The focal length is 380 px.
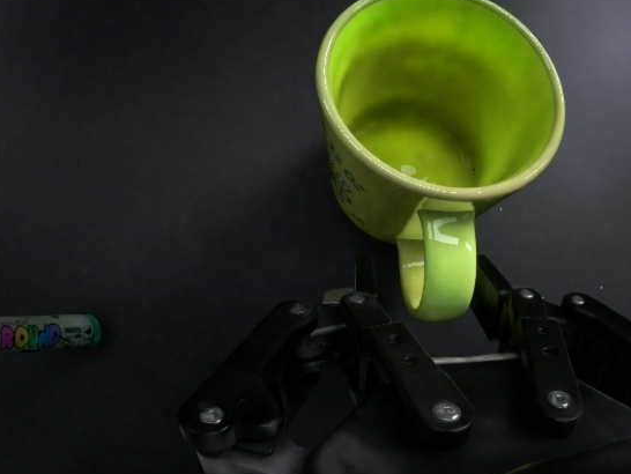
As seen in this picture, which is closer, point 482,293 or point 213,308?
point 482,293

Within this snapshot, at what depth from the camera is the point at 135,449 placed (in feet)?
0.616

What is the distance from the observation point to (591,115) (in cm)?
20.3

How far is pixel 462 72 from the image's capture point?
0.516ft

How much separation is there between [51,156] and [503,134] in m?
0.282

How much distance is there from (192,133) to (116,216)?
69 mm

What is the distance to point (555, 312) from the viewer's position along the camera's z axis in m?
0.112

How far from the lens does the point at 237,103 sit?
220 mm

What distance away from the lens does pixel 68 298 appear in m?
0.207

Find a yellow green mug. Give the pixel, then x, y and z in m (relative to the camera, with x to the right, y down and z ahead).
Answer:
(465,88), at (0.071, -0.072, 0.166)

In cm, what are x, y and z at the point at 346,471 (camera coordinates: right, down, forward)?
(0.5, 4.3, 6.1)

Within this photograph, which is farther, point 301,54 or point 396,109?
point 301,54

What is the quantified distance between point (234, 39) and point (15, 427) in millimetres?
314

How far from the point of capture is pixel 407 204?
0.119m

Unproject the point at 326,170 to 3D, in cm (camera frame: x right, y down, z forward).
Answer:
(0.6, -3.6, 20.8)

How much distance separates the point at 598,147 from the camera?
199 millimetres

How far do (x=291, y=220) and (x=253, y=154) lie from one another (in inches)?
1.77

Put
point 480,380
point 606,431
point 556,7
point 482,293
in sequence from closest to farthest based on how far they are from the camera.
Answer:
point 606,431 → point 480,380 → point 482,293 → point 556,7
